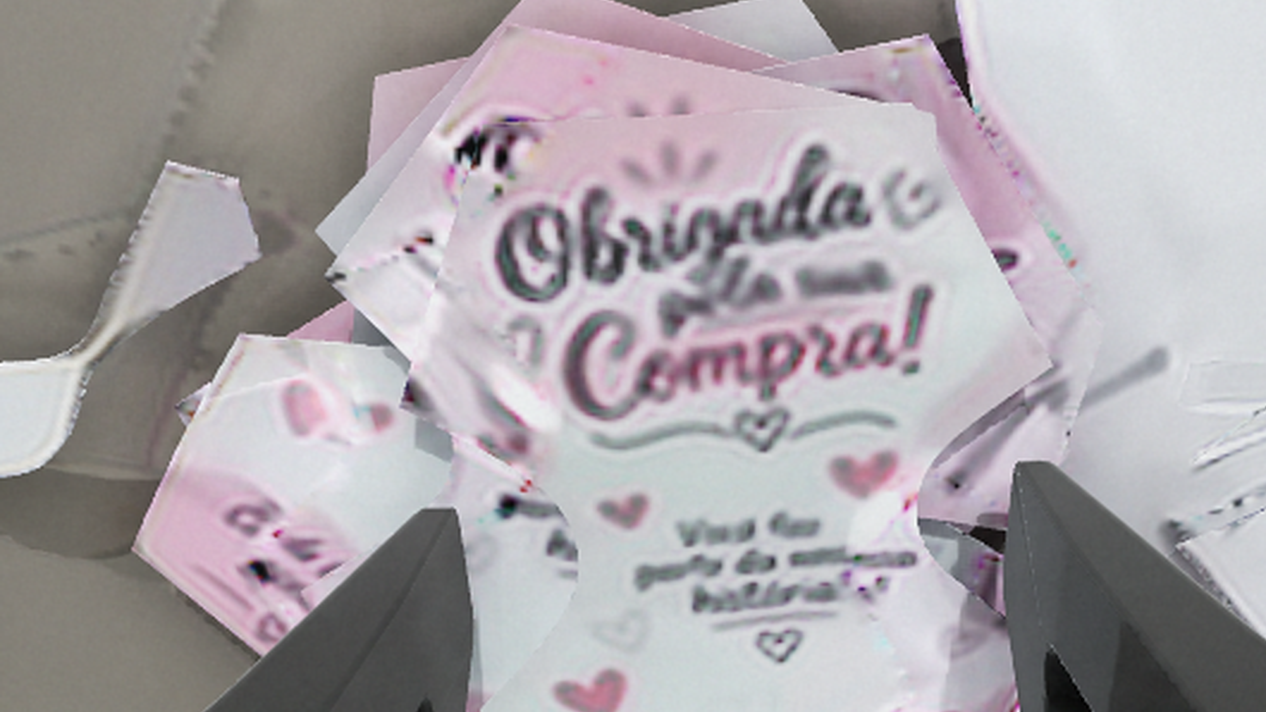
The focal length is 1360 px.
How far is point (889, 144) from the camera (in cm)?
9.8
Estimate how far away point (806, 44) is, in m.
0.10
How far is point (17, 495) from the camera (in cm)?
12.9
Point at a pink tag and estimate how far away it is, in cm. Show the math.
Pixel: (741, 436)
Edge pixels: (442, 430), (964, 430)
Apparent span = 964 - 442 = 522 px
Real span ≈ 4.2 cm
Depth = focal length · real span / apparent span = 1360 · 4.2 / 522 = 10.9 cm
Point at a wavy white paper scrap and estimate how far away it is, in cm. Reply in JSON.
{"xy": [158, 266], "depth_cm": 9.6}
